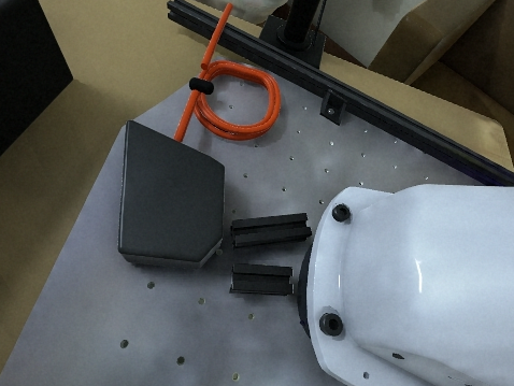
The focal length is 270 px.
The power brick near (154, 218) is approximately 8 cm in width.
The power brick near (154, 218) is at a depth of 20 cm.
